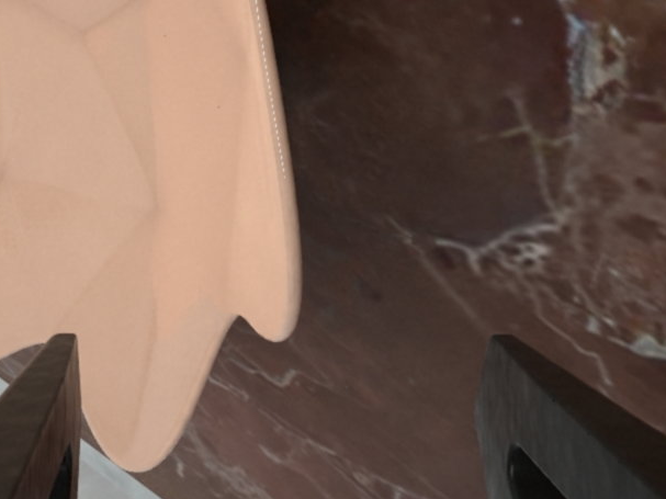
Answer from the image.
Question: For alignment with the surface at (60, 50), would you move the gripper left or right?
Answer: Left

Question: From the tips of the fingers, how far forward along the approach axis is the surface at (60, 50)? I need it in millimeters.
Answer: Approx. 154 mm

